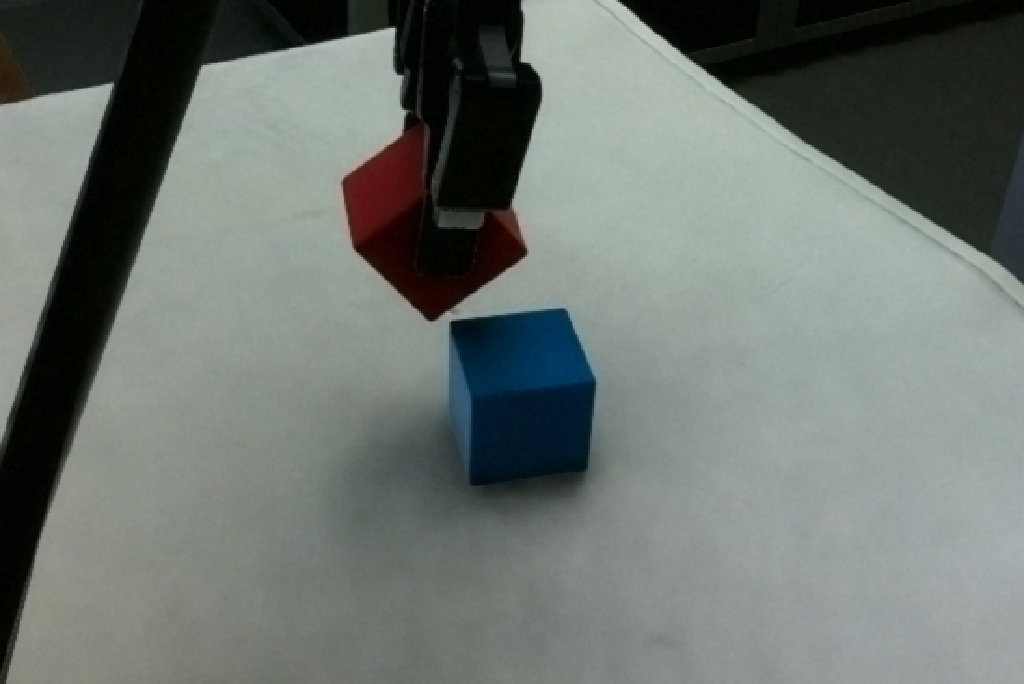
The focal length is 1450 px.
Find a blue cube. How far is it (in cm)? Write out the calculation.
Location: (499, 394)
Opposite edges: (513, 313), (531, 478)
Apparent size = √((531 − 513)² + (478 − 313)²) = 166 px
Real size ≈ 6.8 cm
Depth = focal length × real size ÷ apparent size = 1450 × 6.8 ÷ 166 = 59.4 cm
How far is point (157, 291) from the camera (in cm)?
67.7
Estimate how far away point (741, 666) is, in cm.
52.4
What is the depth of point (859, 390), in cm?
65.6
